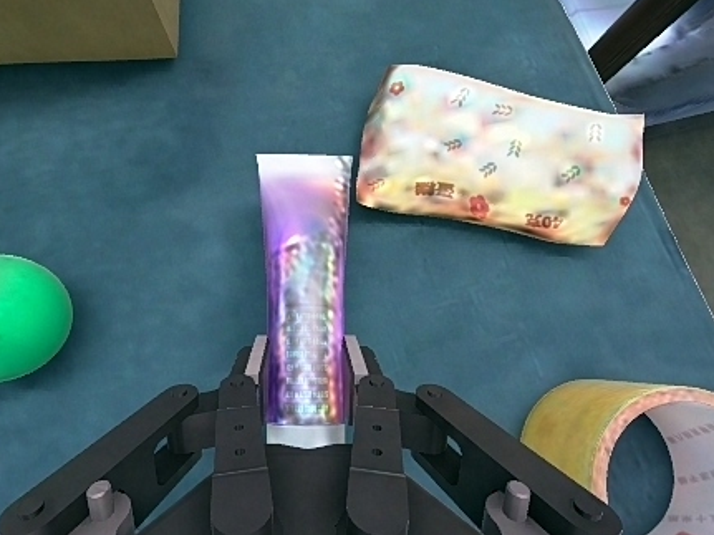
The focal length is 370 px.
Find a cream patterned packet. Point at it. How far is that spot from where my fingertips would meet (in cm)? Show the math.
Where the fingertips would meet: pixel (306, 362), depth: about 16.9 cm
Cream patterned packet: pixel (514, 184), depth: about 20.5 cm
Ahead = object depth - fingertip depth = 20.5 - 16.9 = 3.6 cm
Right of the fingertips: about 11.5 cm
Down from the fingertips: about -8.9 cm
Distance = sqrt(ahead^2 + right^2 + down^2) = sqrt(3.6^2 + 11.5^2 + (-8.9)^2) = 15.0 cm
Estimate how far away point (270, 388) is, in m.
0.16
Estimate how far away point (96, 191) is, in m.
0.23
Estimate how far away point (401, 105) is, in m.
0.22
